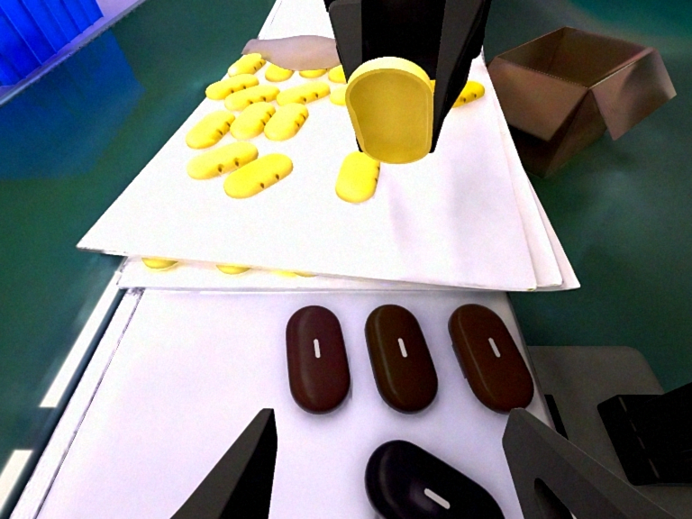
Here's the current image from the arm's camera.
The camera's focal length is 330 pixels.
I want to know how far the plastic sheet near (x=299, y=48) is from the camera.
Seen from the camera, the plastic sheet near (x=299, y=48) lies at a depth of 21.7 inches.
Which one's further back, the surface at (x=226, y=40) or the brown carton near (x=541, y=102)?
As for the surface at (x=226, y=40) and the brown carton near (x=541, y=102), the farther away is the brown carton near (x=541, y=102).
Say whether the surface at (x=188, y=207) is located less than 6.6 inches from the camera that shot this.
No
